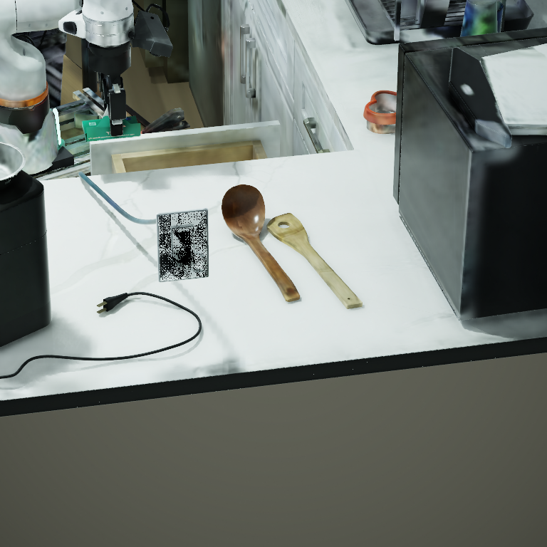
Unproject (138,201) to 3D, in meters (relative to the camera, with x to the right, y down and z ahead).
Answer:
(-0.237, -0.127, 3.569)

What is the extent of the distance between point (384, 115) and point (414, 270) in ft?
1.500

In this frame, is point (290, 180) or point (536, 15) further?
point (536, 15)

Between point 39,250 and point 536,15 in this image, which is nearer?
point 39,250

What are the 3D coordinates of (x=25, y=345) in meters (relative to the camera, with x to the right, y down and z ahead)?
(-0.390, 0.113, 3.204)

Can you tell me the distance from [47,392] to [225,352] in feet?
0.950

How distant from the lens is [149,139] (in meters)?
3.879

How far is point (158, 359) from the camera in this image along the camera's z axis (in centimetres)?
317.6

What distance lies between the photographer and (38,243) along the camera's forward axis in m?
3.150

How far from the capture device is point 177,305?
328.8cm

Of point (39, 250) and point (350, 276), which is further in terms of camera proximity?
point (350, 276)

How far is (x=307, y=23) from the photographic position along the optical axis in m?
4.152

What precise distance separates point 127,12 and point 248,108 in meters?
1.442

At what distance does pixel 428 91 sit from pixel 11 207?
2.270 feet

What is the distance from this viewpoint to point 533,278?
323.2 cm

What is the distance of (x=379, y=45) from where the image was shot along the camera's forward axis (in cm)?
407.2

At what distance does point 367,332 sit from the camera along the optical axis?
3240 mm
